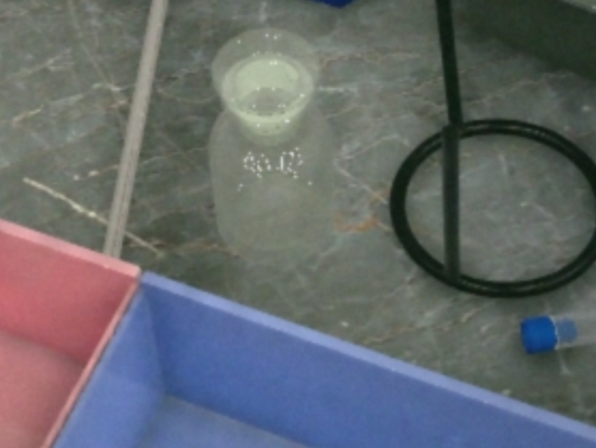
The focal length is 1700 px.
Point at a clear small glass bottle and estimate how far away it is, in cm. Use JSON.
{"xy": [290, 159], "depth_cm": 60.8}
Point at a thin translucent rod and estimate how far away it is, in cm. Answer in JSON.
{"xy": [138, 103], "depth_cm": 70.0}
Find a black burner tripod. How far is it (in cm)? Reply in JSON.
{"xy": [444, 24], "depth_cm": 63.5}
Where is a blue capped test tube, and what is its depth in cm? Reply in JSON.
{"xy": [586, 326], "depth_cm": 60.5}
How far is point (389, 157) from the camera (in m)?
0.676
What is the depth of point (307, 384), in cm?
56.5
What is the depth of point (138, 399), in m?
0.594
